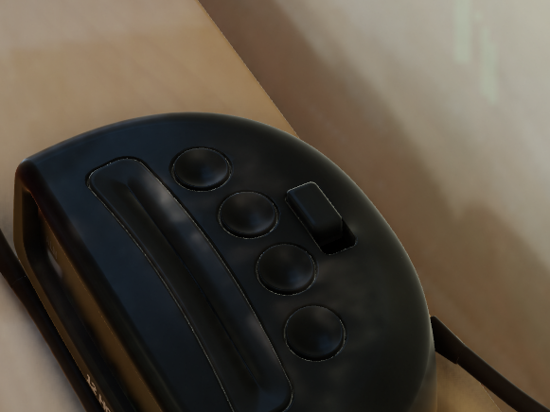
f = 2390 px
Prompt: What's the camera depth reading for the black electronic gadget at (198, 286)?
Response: 45.8 cm.

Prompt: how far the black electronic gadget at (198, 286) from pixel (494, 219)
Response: 8.3 cm.

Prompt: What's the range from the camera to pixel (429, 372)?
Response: 46.1 cm.

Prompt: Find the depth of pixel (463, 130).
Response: 50.4 cm.

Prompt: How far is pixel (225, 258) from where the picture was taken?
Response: 46.0 cm.

